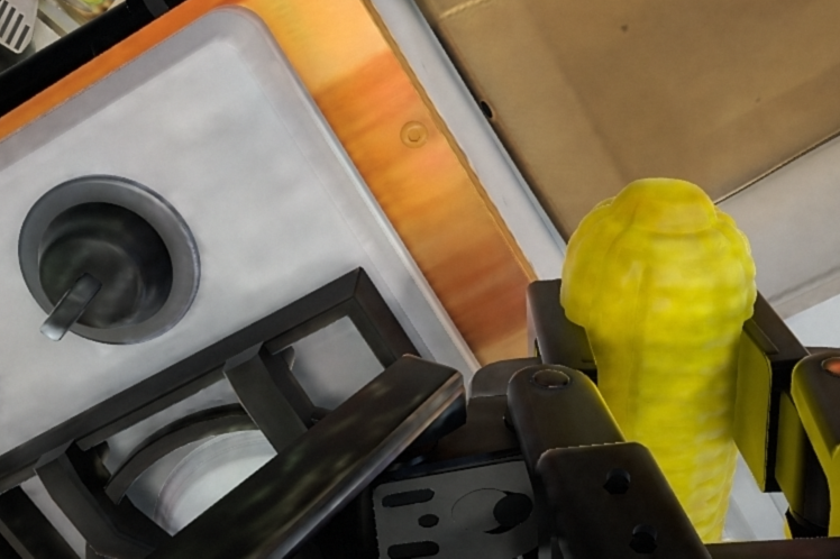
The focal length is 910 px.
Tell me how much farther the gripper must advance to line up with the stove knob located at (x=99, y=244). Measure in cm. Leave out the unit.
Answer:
6.2
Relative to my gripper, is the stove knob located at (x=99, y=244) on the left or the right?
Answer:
left
